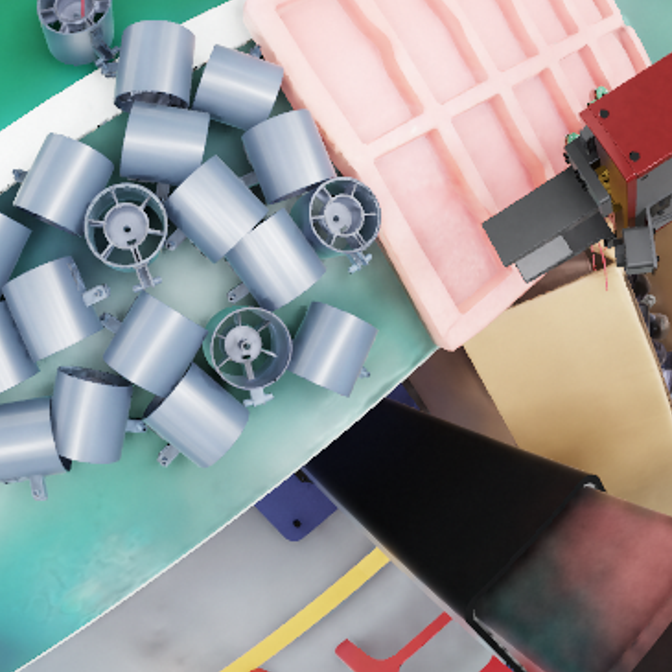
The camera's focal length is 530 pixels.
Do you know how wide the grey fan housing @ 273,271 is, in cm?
7.1 cm
